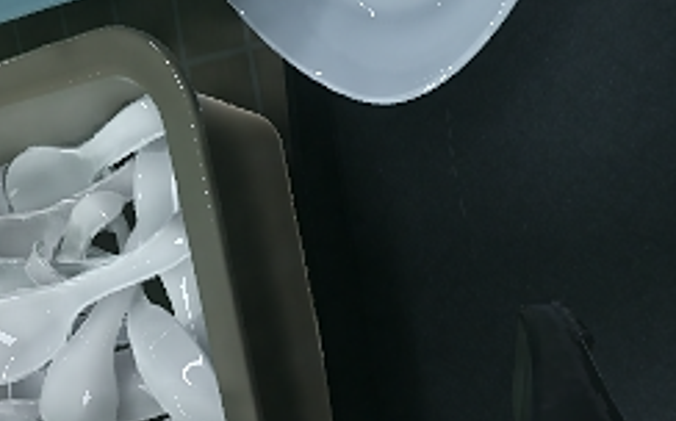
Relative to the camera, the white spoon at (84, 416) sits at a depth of 30 cm.
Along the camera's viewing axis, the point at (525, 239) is 25 cm out.
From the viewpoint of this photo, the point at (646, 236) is 23 cm away.
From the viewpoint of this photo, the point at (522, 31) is 24 cm away.
